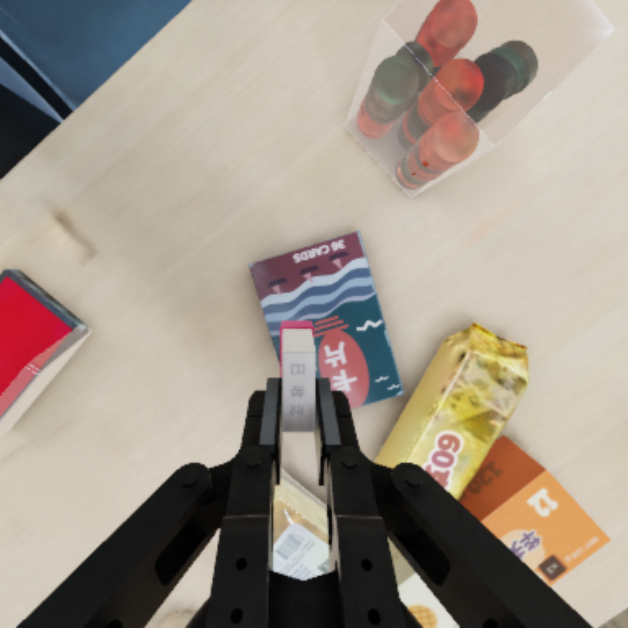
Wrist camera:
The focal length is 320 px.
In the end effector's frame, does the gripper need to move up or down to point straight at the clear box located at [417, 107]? up
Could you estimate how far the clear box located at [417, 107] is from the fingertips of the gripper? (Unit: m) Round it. 0.18 m
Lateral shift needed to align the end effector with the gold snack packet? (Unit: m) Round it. right by 0.13 m
